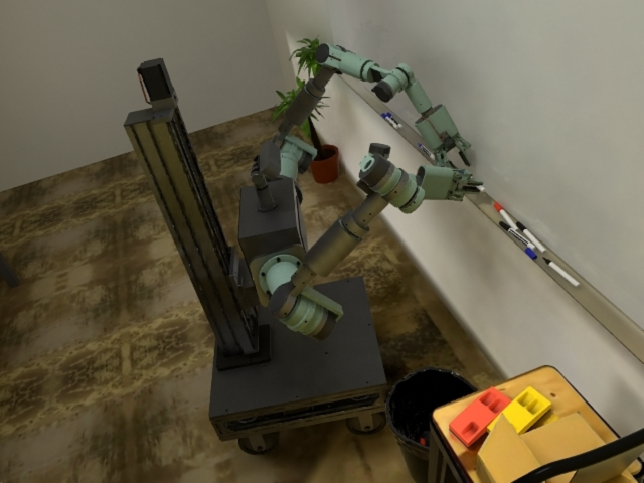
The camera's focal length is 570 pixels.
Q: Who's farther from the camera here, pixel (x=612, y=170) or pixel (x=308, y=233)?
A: pixel (x=308, y=233)
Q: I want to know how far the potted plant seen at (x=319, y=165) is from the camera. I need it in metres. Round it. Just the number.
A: 3.4
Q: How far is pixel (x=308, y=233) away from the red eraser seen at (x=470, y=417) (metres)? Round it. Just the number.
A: 2.0
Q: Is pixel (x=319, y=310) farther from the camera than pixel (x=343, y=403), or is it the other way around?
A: pixel (x=343, y=403)
